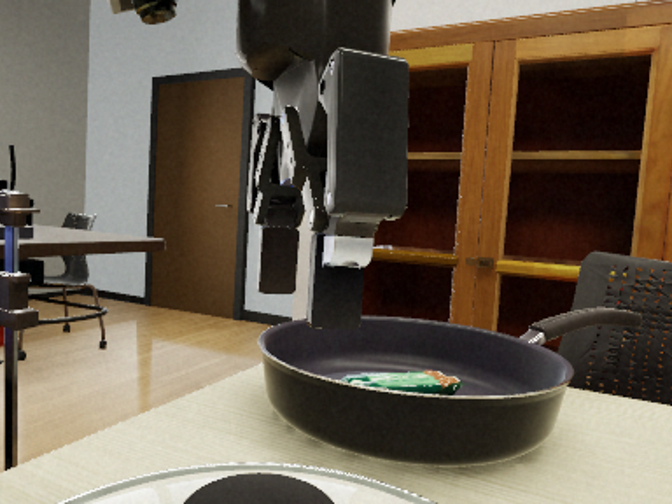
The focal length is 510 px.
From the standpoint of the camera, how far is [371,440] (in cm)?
35.9

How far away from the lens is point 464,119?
4.782ft

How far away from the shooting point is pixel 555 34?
1.35 meters

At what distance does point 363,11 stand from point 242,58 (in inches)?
2.27

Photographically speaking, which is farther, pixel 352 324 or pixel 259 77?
pixel 259 77

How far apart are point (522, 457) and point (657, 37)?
4.133 ft

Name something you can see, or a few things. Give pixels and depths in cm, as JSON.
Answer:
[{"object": "black frying pan", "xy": [303, 373], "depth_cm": 37.6}]

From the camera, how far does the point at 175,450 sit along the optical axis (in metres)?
0.36

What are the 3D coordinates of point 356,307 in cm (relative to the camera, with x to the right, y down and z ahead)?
(0.8, 2.2, 20.6)

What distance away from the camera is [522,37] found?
1382 mm

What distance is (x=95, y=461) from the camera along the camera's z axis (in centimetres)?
34.0

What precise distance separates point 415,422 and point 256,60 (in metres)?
0.25

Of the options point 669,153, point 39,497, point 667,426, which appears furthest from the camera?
point 669,153

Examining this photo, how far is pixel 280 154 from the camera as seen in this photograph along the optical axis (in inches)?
9.97

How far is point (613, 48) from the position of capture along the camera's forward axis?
1.30 m

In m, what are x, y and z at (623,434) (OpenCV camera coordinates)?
(0.252, 0.161, 0.462)

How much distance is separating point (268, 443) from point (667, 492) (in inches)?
11.05

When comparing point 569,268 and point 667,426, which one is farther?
point 569,268
